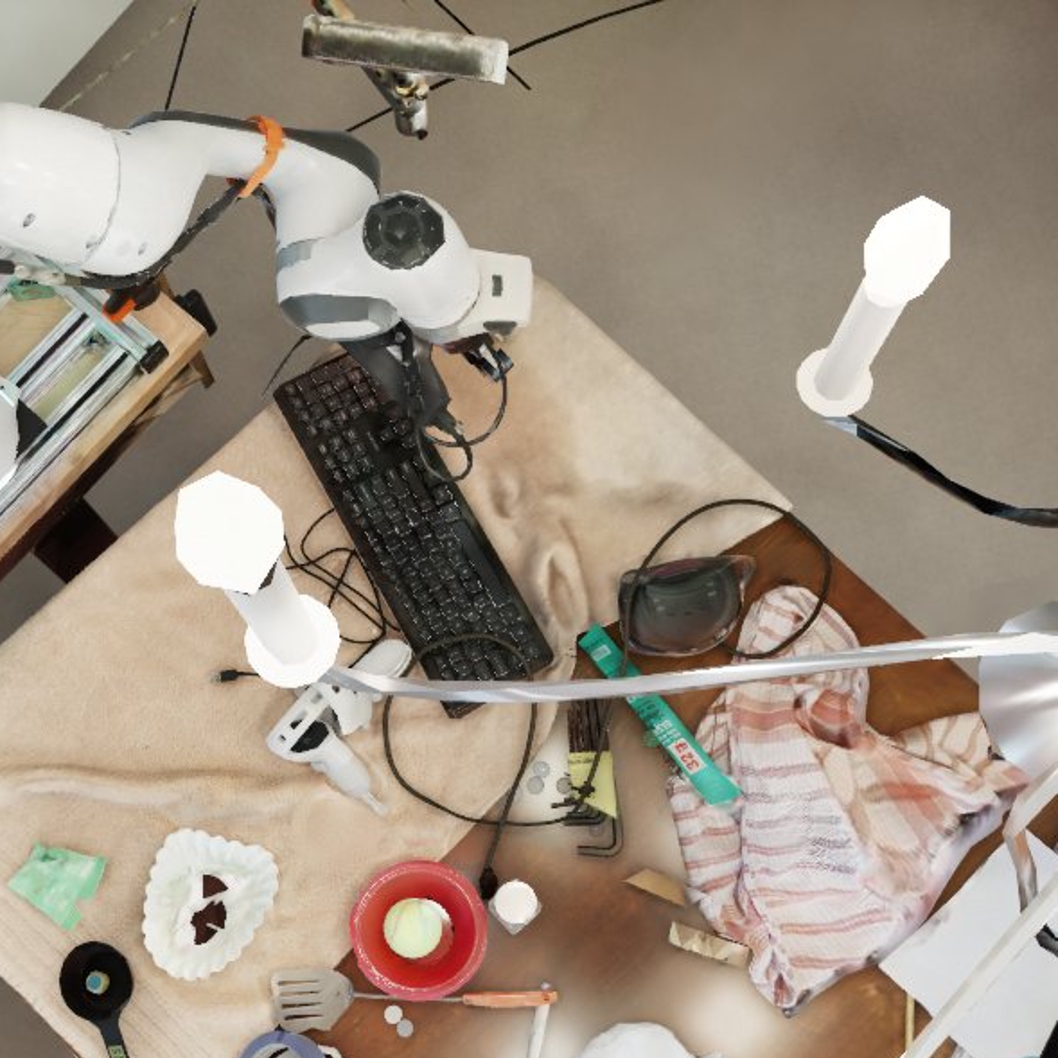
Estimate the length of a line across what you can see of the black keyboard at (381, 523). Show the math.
True size ≈ 36.9 cm
Endpoints: (296, 376), (448, 637)
Apparent size = √((448 - 296)² + (637 - 376)²) = 302 px
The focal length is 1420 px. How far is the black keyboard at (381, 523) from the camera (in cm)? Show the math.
Distance = focal length × true size / apparent size = 1420 × 36.9 / 302 = 173.5 cm
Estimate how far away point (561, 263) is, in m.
2.545
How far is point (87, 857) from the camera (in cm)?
161.1
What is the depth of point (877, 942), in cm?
149.4
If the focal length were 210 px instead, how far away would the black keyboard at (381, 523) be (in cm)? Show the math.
Distance = focal length × true size / apparent size = 210 × 36.9 / 302 = 25.7 cm
